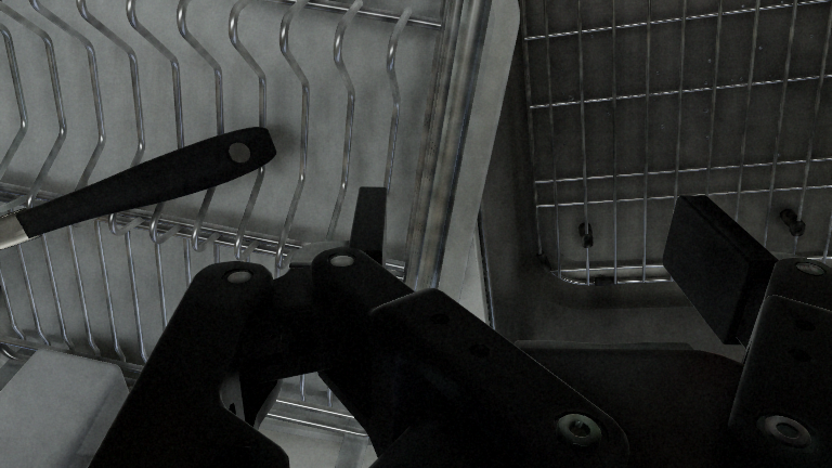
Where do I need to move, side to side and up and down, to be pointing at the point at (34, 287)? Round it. Just 30 centimeters to the left and 16 centimeters down.
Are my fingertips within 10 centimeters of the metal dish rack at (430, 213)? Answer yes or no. Yes
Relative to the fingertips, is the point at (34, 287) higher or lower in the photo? In the photo, the point at (34, 287) appears lower than the fingertips.
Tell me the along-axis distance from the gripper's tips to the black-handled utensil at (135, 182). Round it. About 13 centimeters.
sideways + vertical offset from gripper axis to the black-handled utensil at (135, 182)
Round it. The sideways and vertical offset from the gripper's axis to the black-handled utensil at (135, 182) is 17 centimeters to the left and 4 centimeters down.
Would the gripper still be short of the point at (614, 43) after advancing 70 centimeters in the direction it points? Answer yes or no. No
